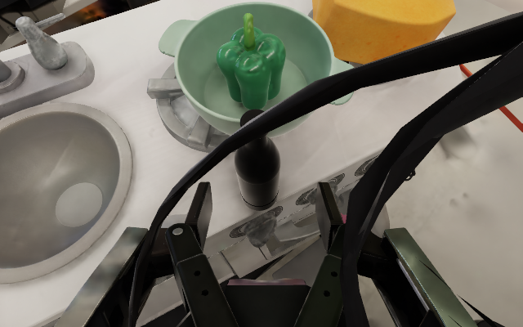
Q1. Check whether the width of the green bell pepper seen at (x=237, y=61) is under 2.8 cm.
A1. Nope

